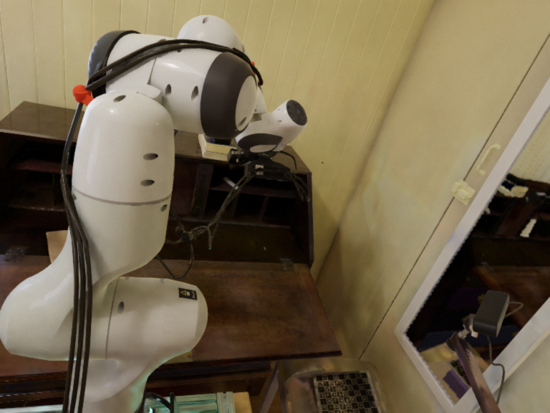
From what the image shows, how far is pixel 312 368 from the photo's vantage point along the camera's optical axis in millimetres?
1256

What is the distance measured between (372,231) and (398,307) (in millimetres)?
371

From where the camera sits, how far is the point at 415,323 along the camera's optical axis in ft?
4.232

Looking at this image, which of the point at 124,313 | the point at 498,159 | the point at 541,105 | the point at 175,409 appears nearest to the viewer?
the point at 124,313

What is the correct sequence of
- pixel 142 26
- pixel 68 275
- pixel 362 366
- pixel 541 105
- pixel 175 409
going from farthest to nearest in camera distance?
pixel 362 366 → pixel 142 26 → pixel 541 105 → pixel 175 409 → pixel 68 275

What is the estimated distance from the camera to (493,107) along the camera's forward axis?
1093 mm

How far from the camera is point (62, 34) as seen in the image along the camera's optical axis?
1119mm

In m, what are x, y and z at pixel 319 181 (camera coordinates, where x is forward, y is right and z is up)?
(1.706, 0.225, 0.128)

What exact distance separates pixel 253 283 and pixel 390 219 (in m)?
0.738

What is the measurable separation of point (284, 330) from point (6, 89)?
48.13 inches

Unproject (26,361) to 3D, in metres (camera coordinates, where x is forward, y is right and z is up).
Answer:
(0.733, -0.535, -0.333)

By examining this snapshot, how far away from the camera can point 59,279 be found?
0.395m

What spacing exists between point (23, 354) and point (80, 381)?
0.356 feet

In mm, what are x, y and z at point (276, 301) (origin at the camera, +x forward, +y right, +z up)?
(1061, 3, -296)

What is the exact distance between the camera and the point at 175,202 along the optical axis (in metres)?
1.239

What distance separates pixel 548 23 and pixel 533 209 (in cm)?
52.6

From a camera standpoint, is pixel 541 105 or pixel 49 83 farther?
pixel 49 83

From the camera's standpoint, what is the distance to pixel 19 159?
106.4 centimetres

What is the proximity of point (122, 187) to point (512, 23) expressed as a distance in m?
1.268

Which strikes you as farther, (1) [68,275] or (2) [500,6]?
(2) [500,6]

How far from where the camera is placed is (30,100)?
1192 millimetres

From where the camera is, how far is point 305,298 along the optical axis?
1.106 metres

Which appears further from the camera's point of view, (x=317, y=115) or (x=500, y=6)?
(x=317, y=115)
